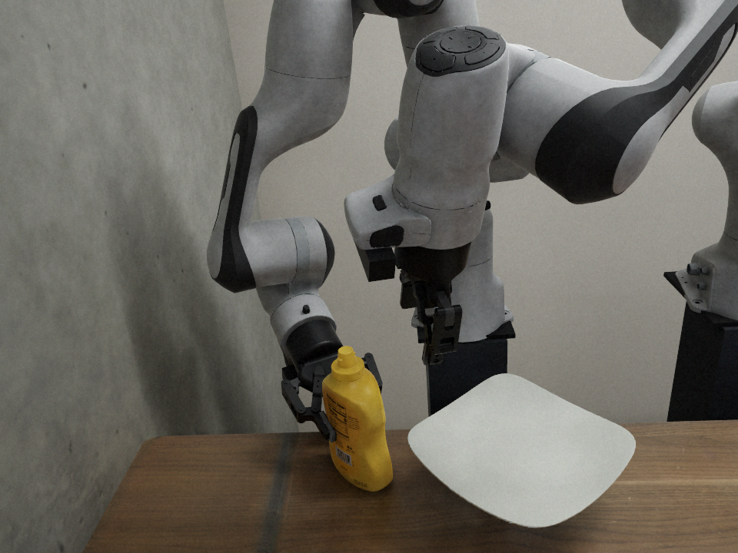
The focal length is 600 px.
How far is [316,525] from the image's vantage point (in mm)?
727

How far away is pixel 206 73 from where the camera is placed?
4.218 ft

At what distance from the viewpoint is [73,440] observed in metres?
0.710

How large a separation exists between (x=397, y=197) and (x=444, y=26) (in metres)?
0.365

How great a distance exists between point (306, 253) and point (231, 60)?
850 millimetres

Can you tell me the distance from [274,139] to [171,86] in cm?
45.4

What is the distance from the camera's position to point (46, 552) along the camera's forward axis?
647mm

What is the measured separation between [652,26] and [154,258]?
760 mm

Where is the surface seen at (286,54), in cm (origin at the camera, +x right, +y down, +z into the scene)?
(-9.8, -26.3, 70.8)

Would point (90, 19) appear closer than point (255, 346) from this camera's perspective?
Yes

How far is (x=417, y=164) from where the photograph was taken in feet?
1.670

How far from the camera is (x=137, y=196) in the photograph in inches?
36.31

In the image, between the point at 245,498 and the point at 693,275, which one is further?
the point at 693,275

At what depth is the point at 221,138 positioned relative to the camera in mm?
1360

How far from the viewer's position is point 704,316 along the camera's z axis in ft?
3.540

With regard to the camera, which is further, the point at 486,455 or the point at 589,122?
the point at 486,455

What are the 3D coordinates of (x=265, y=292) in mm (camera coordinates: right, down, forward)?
(-158, 24, 909)
